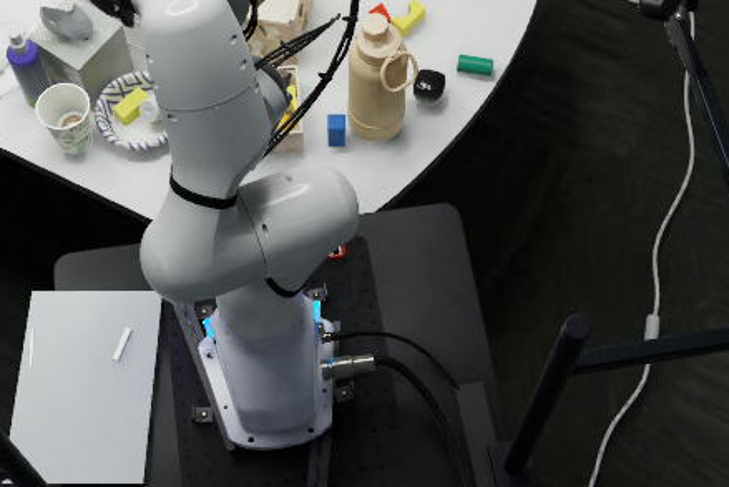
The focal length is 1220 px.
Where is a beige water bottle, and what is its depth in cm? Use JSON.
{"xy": [386, 112], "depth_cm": 195.5}
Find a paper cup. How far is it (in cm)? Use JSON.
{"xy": [65, 102], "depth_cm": 201.5}
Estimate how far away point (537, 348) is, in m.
2.653
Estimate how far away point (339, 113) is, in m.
2.068
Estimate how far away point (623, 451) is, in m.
2.544
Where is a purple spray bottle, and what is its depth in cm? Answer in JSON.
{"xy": [30, 80], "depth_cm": 200.4}
